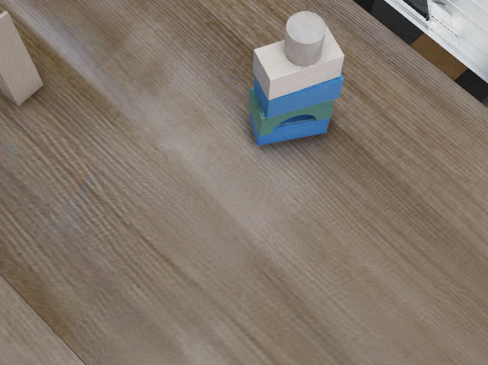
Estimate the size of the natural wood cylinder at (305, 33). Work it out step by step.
True size ≈ 4.1 cm
Opposite edges: (301, 66), (308, 11)
Size in pixels = sqrt((308 - 301)^2 + (66 - 11)^2) = 55 px
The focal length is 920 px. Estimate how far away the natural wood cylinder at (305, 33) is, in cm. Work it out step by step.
Distance from the camera = focal length * true size / size in pixels = 920 * 4.1 / 55 = 68.6 cm
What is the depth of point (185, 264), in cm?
70.4
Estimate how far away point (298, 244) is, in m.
0.719
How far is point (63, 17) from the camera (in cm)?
82.2
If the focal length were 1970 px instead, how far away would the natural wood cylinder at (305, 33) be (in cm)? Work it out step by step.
Distance from the camera = focal length * true size / size in pixels = 1970 * 4.1 / 55 = 146.9 cm
